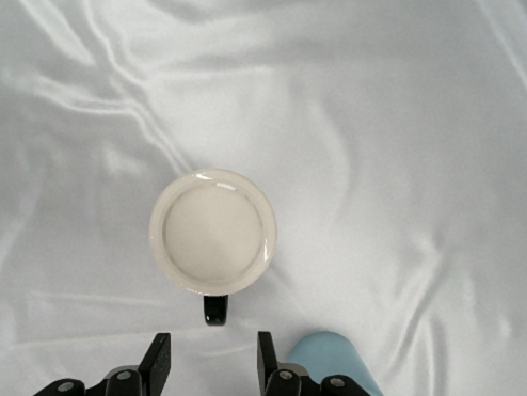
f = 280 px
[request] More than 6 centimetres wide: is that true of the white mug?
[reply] yes
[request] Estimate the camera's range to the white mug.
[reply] 19.0 centimetres
